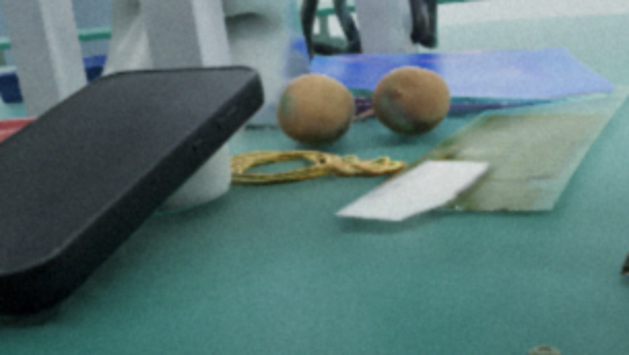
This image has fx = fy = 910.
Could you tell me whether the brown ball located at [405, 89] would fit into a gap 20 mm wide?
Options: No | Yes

No

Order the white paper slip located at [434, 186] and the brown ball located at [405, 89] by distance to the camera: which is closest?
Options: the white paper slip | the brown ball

the white paper slip

